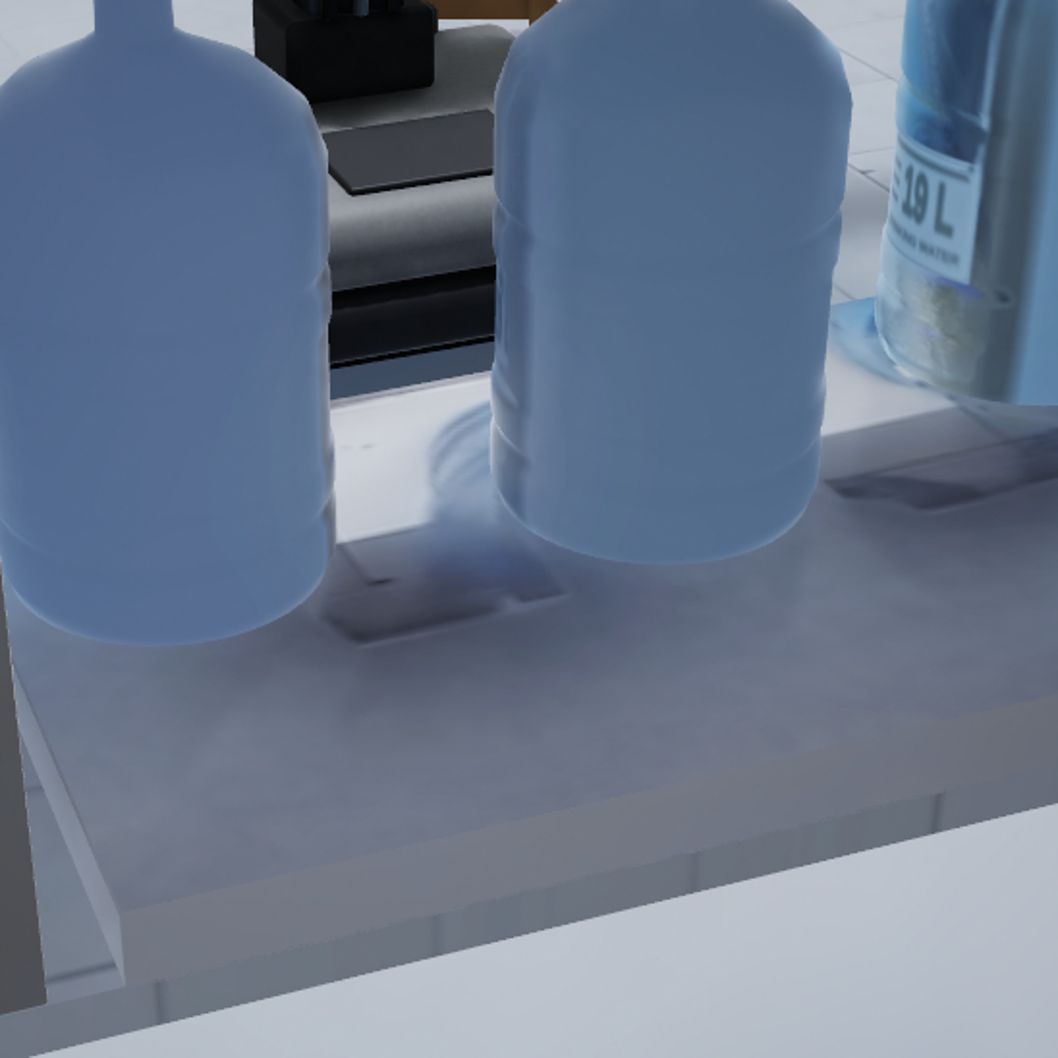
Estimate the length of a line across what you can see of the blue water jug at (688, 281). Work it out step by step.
Actual size ≈ 25.6 cm
Edges: (496, 279), (831, 284)
Apparent size = √((831 − 496)² + (284 − 279)²) = 335 px
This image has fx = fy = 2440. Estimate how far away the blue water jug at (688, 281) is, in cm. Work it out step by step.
Distance = focal length × actual size ÷ apparent size = 2440 × 25.6 ÷ 335 = 186.5 cm
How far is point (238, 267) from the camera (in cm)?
169.5
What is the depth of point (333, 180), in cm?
230.3
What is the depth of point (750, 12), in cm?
178.7
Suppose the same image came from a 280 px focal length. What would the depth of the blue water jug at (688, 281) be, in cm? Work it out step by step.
Distance = focal length × actual size ÷ apparent size = 280 × 25.6 ÷ 335 = 21.4 cm
